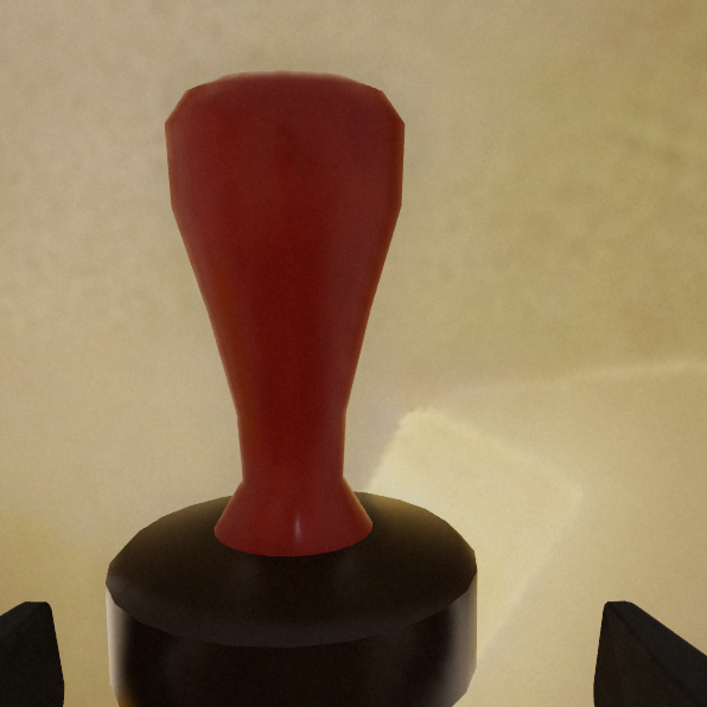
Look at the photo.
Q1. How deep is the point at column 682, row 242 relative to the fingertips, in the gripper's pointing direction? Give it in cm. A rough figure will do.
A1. 3 cm.

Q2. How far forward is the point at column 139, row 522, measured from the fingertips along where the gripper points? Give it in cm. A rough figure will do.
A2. About 3 cm.

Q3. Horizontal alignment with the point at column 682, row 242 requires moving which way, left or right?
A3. It's right for the point at column 682, row 242.

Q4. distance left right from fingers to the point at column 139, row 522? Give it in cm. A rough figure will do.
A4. That's 3 cm left.

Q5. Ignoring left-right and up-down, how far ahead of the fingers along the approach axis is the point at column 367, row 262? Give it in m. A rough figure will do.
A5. The point at column 367, row 262: 0.01 m.

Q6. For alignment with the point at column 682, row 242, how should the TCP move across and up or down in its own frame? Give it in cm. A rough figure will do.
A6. It's 5 cm right and 4 cm up.

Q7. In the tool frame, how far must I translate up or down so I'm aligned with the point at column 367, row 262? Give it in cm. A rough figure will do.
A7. You'd move 4 cm up.

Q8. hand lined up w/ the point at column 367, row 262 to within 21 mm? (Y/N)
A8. N

